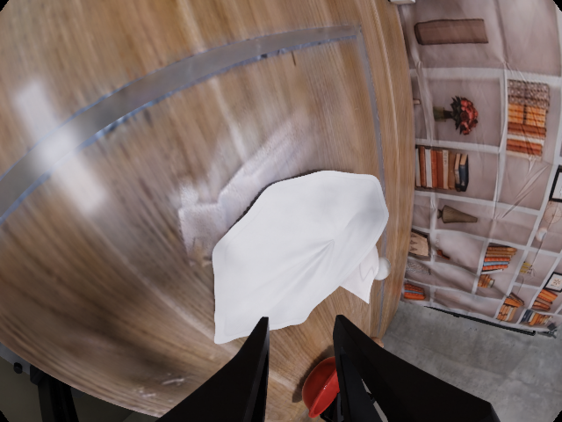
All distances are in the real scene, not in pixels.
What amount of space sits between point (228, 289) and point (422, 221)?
73.4 cm

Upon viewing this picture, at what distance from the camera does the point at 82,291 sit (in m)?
0.099

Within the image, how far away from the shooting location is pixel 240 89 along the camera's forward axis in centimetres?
15.0

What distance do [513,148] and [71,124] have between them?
715mm

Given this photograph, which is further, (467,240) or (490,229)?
(467,240)

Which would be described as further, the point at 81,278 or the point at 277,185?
the point at 277,185

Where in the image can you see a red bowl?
(322, 376)

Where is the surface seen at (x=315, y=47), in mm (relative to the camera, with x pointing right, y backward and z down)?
(34, -194, -162)

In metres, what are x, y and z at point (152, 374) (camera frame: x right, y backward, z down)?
(-0.105, -0.142, 0.133)

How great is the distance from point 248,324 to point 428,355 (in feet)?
3.822

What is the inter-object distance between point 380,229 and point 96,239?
0.300 meters

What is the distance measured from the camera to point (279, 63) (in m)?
0.169

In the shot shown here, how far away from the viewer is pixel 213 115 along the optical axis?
0.142 m

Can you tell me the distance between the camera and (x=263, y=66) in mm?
159

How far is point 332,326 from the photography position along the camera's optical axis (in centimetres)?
39.3

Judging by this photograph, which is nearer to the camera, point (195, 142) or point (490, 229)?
point (195, 142)

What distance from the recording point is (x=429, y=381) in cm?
4.0

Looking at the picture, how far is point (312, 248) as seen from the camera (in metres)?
0.238
